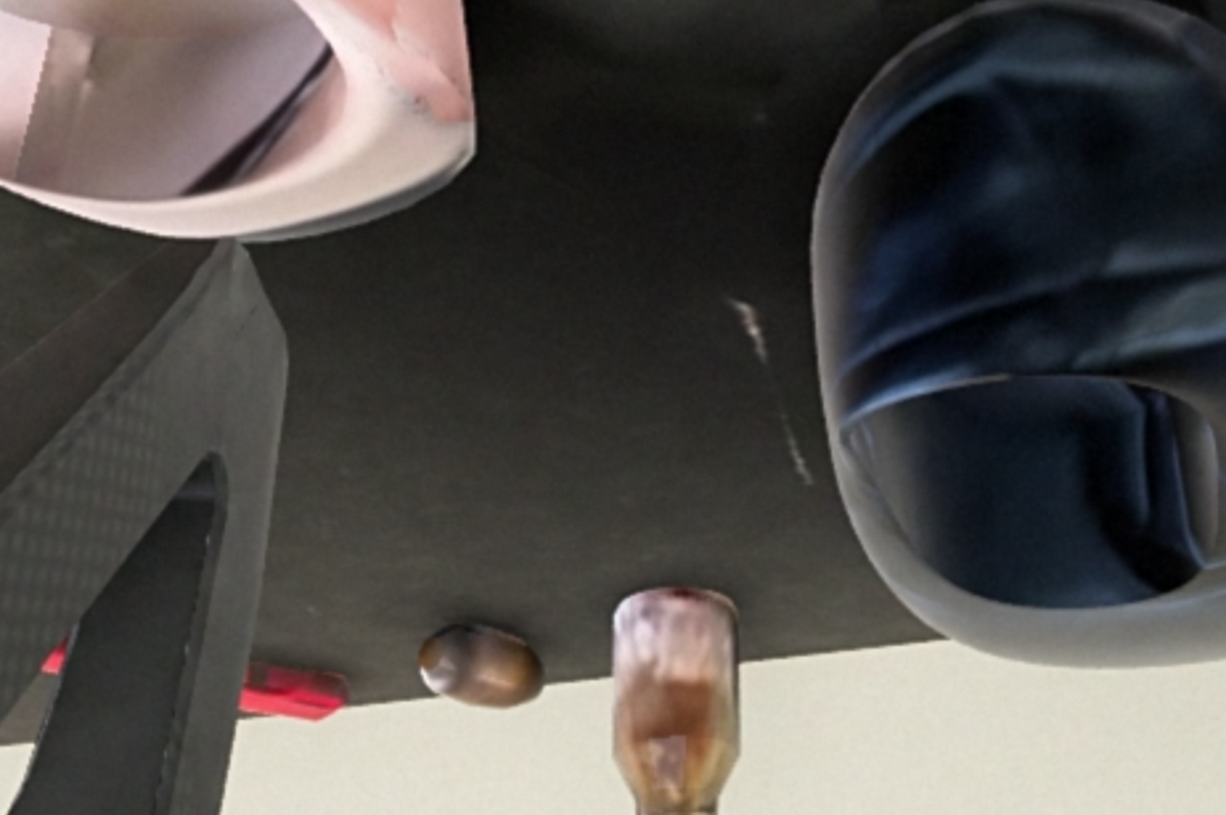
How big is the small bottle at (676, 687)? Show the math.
Physical size ~ 6.2 cm
Opposite edges: (676, 588), (676, 811)
Size in the image = 811 - 588 = 223 px
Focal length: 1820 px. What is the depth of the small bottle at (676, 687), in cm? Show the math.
Distance from the camera = focal length * physical size / size in the image = 1820 * 6.2 / 223 = 50.6 cm
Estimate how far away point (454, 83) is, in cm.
27.9
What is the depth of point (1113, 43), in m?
0.293
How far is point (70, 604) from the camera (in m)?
0.093
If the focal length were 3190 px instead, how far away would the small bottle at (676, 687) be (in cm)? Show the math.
Distance from the camera = focal length * physical size / size in the image = 3190 * 6.2 / 223 = 88.7 cm
